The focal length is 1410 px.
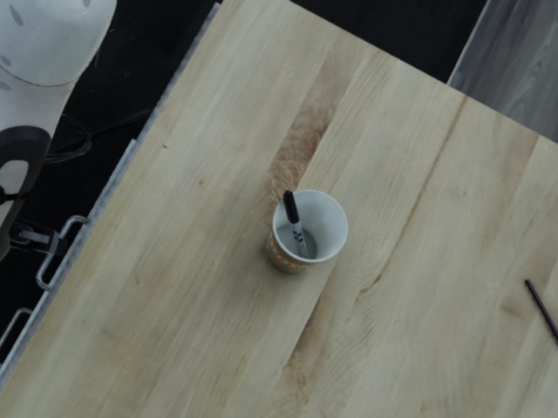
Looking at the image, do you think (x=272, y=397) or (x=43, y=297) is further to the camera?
(x=43, y=297)

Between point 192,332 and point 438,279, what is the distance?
31.8cm

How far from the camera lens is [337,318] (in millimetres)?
1703

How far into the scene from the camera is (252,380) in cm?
165.6

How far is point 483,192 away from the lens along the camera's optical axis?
1.798 meters

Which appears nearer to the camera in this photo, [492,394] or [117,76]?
[492,394]

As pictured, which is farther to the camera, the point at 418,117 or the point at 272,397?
the point at 418,117

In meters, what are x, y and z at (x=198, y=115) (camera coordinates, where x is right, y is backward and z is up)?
(-0.100, -1.751, 0.117)

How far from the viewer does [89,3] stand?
1.239 m

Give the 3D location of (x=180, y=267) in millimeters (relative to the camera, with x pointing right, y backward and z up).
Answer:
(-117, -1683, -70)

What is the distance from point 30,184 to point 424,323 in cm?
56.4

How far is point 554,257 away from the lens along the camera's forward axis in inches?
70.44

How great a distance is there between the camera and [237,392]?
1648 mm

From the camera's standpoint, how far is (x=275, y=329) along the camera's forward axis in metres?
1.682

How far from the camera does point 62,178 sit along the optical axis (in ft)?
8.561

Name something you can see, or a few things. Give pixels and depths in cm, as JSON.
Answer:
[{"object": "marker", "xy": [301, 242], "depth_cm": 166.5}, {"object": "thin dark rod", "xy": [547, 315], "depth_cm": 175.3}]

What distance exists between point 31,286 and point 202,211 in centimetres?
90.3

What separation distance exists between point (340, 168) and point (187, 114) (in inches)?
7.98
